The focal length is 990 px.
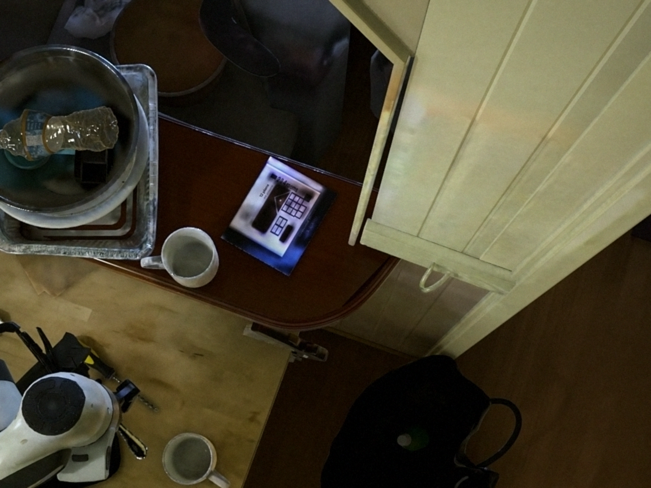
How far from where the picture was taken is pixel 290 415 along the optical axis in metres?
2.643

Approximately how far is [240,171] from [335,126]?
0.988 metres

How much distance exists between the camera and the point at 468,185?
120.1 centimetres

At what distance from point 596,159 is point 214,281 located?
0.796m

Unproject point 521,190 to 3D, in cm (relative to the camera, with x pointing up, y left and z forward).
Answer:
(6.2, -22.8, 115.5)

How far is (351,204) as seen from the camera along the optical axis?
5.442ft

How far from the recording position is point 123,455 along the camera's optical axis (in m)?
1.715

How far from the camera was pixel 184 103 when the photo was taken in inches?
90.00

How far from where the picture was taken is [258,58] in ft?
6.931

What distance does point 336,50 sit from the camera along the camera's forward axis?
2165 mm

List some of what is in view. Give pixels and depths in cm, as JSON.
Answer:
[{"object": "black bag", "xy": [411, 442], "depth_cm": 226.9}, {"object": "white mug", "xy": [196, 258], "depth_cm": 162.5}, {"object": "black clamp", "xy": [282, 336], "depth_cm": 167.4}, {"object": "booklet", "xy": [263, 215], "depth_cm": 164.7}, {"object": "clear bottle", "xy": [23, 132], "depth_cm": 148.6}]

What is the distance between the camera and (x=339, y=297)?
1.623 meters

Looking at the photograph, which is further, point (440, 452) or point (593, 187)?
point (440, 452)

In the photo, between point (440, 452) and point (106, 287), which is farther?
point (440, 452)

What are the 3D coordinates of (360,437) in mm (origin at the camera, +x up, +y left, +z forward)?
(-449, -82, 2306)

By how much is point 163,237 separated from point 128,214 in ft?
0.229

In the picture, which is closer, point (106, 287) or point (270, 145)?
point (106, 287)

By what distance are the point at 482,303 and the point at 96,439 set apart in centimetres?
74.7
